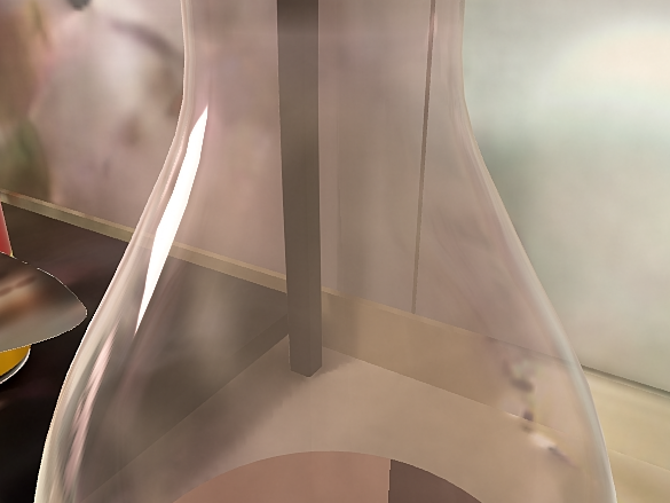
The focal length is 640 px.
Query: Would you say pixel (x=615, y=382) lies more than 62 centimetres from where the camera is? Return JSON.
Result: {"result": false}
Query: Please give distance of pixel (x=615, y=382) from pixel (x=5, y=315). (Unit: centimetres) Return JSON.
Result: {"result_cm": 21.9}
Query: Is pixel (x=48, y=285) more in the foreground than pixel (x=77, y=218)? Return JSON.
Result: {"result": true}
